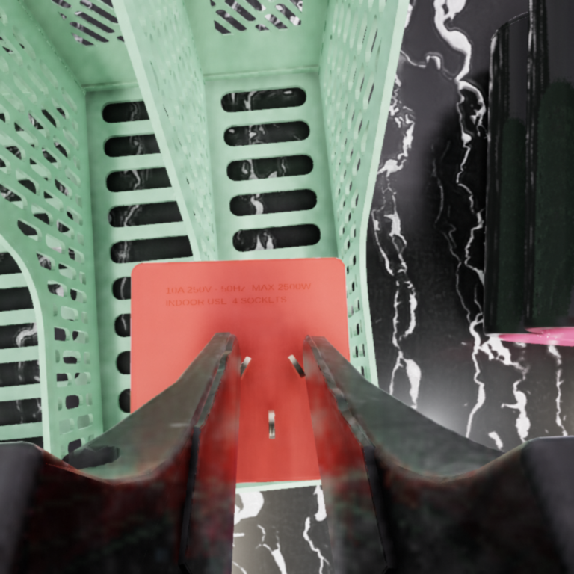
Pixel (223, 71) or the green file rack @ (191, 50): which one is farther away from the camera? Answer: pixel (223, 71)
Of the two, pixel (1, 79) and pixel (332, 406), which is closest to the camera? Answer: pixel (332, 406)
Between pixel (501, 172) and pixel (409, 423), what's closest to the camera? Answer: pixel (409, 423)
quick check: pixel (335, 39) or pixel (247, 108) closer to cam? Answer: pixel (335, 39)
How far apart are the green file rack @ (191, 50) and pixel (409, 423) in real space, point to point? Answer: 296 mm
Give the 3D distance separating pixel (335, 39) and pixel (332, 406). Answer: 250 mm
